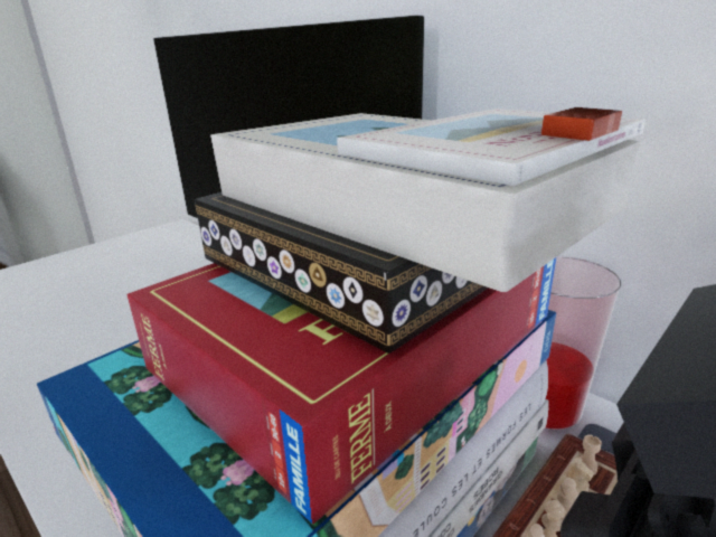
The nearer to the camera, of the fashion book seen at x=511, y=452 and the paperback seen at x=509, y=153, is the paperback.
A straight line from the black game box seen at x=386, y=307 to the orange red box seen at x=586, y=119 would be 137 mm long.
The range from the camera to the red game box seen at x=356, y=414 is 235 mm.
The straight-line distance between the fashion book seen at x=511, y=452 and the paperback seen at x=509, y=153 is 292 mm.
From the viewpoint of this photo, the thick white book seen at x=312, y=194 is 281 mm away.
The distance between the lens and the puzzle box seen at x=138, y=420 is 306 mm.
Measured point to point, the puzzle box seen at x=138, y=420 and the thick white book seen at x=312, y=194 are 185 mm apart.
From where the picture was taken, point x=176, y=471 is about 268 mm away.
